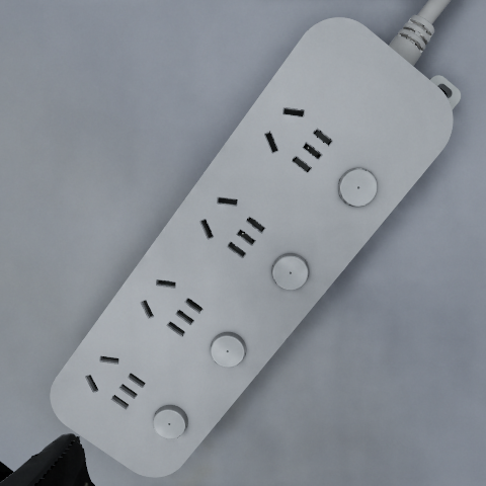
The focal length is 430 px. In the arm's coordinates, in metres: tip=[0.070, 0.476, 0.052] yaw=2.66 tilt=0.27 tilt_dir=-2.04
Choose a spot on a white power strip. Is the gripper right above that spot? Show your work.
White power strip: at (144, 359)
Spot straight below the gripper: (290, 320)
Gap right in the image ~ -0.062 m
Gap up in the image ~ -0.015 m
Image right, in the arm's axes = (cos(yaw), sin(yaw)) = (cos(2.66), sin(2.66)) = (-0.886, 0.463)
Image up, in the arm's axes = (-sin(yaw), cos(yaw)) = (-0.463, -0.886)
Move = gap right * image right + gap up * image up = -0.062 * (-0.886, 0.463) + (-0.015) * (-0.463, -0.886) = (0.062, -0.015) m
Target = tip + move = (0.070, 0.476) + (0.062, -0.015) = (0.132, 0.461) m
Distance to move = sqrt(0.062**2 + (-0.015)**2) = 0.064 m
Lined up (within 0.02 m)? 0.064 >= 0.02, so no
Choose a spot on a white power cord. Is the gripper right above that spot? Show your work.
White power cord: at (430, 7)
Spot straight below the gripper: (290, 320)
Gap right in the image ~ 0.055 m
Gap up in the image ~ 0.119 m
Image right, in the arm's axes = (cos(yaw), sin(yaw)) = (cos(2.66), sin(2.66)) = (-0.886, 0.463)
Image up, in the arm's axes = (-sin(yaw), cos(yaw)) = (-0.463, -0.886)
Move = gap right * image right + gap up * image up = 0.055 * (-0.886, 0.463) + 0.119 * (-0.463, -0.886) = (-0.104, -0.080) m
Target = tip + move = (0.070, 0.476) + (-0.104, -0.080) = (-0.034, 0.396) m
Distance to move = sqrt((-0.104)**2 + (-0.080)**2) = 0.131 m
Lined up (within 0.02 m)? 0.131 >= 0.02, so no
